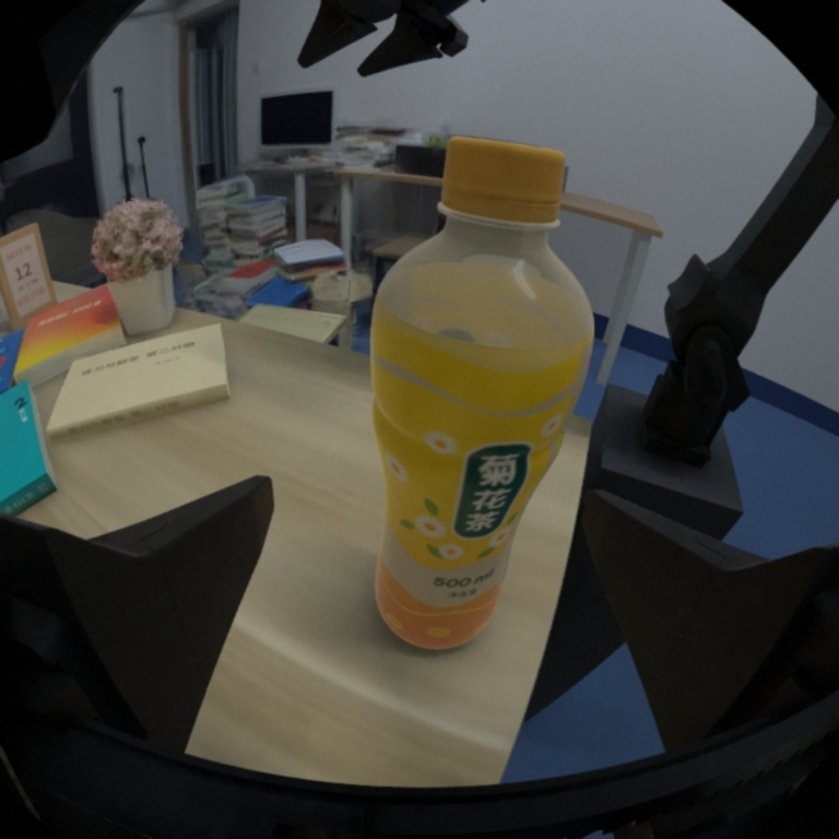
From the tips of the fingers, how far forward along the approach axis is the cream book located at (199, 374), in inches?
10.0in
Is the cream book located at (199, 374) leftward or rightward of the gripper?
left
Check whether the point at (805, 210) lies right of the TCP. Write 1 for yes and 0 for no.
1
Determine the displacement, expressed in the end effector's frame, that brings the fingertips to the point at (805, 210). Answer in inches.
right by 10.6in; up by 5.4in; forward by 4.6in
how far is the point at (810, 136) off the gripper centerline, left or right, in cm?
right by 28.7cm
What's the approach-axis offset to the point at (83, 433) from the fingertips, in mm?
188mm
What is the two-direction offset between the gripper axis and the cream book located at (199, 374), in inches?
left by 7.9in; down by 0.6in
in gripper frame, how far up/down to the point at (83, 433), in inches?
down by 2.0in
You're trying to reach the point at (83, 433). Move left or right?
left
